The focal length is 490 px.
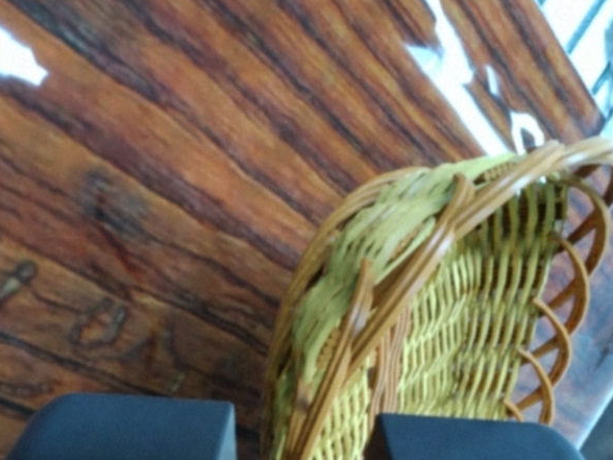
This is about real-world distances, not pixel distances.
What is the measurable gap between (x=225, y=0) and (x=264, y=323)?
0.144 metres

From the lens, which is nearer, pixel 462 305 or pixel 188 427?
pixel 188 427

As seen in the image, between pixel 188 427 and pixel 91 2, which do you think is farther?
pixel 91 2

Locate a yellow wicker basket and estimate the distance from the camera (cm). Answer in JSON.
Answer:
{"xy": [398, 249], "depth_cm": 11.1}

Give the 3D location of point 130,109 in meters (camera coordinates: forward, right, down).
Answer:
(0.183, -0.067, -0.045)

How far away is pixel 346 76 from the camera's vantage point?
0.227 meters

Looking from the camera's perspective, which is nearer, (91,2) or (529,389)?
(91,2)

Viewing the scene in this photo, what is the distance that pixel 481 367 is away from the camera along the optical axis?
8.38 inches

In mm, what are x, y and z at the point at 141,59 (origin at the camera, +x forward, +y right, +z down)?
(181, -62, -62)

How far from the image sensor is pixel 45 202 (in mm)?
176

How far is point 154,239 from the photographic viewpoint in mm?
200

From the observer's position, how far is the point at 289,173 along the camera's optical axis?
22.5 centimetres

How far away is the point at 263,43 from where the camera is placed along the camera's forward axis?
20.3cm

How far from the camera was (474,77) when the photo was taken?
0.874ft

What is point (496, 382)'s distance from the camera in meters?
0.215

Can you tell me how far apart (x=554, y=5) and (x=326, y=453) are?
0.263 meters

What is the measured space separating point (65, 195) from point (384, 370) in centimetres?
13.5

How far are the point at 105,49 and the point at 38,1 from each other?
0.080 ft
